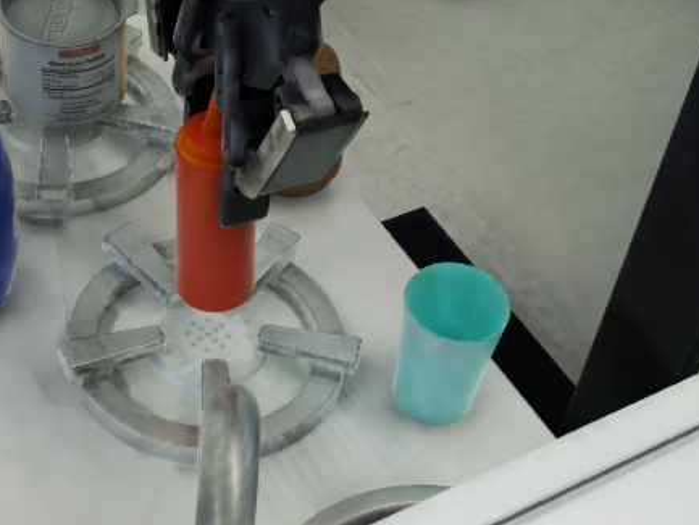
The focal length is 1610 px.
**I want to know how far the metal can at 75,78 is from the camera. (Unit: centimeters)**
80.2 cm

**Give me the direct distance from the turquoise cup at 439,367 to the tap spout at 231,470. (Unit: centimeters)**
21.3 cm

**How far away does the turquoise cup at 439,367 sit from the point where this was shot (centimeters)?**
72.0 cm

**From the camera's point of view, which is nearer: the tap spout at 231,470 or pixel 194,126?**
The tap spout at 231,470

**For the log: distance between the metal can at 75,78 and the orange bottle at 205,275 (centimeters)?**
16.2 cm

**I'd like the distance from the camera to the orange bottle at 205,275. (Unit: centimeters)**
69.6 cm

